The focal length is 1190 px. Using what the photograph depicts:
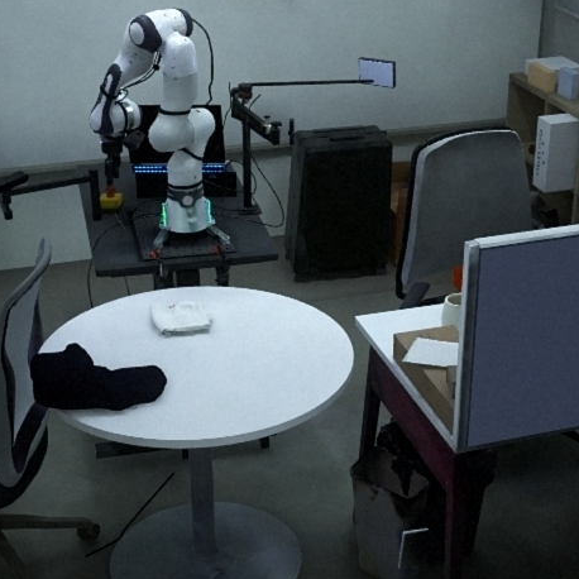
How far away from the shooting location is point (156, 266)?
12.592 feet

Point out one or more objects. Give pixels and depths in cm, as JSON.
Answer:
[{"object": "bin", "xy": [384, 535], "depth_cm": 353.0}, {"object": "suitcase", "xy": [341, 162], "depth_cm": 541.0}, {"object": "black cloth garment", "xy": [65, 383], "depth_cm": 311.4}, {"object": "white paper packet", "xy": [432, 355], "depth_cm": 319.6}]

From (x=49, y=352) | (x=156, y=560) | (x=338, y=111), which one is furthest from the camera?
(x=338, y=111)

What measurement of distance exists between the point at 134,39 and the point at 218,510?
1.553 metres

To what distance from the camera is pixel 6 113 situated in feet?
17.850

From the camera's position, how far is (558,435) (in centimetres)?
437.6

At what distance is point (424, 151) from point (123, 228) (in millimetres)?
1072

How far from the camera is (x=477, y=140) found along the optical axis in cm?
419.7

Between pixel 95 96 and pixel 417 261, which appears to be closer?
pixel 417 261

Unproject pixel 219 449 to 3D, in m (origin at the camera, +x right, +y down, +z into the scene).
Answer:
(-0.255, 0.582, 4.314)

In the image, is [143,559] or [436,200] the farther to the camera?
[436,200]

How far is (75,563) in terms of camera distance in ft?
12.251

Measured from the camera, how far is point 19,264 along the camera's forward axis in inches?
227.35

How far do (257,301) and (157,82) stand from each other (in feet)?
7.148

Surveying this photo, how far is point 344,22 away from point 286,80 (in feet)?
1.292

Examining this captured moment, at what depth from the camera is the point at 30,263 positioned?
5789 millimetres

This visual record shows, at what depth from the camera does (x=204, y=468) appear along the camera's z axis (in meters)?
3.551

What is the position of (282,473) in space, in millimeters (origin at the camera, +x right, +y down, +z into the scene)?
(-24, 647, 4171)
